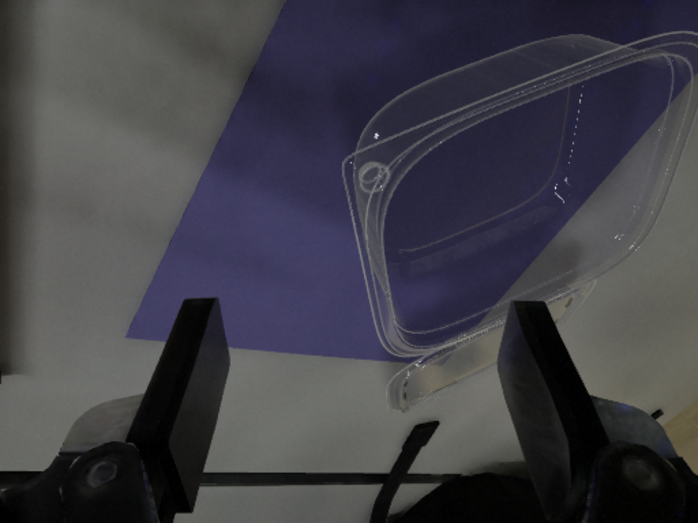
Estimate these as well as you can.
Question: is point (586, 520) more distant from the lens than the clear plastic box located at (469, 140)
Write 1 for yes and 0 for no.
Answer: 0

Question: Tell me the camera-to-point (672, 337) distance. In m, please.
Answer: The camera is 0.615 meters from point (672, 337).

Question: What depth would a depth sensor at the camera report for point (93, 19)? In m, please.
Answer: 0.190 meters, roughly.

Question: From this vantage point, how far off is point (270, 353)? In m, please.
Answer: 0.350 meters.

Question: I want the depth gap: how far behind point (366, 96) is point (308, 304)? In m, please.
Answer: Something like 0.080 meters.

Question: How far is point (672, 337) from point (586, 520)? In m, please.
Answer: Roughly 0.647 meters in a straight line.

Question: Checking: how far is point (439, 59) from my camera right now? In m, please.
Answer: I'd say 0.253 meters.

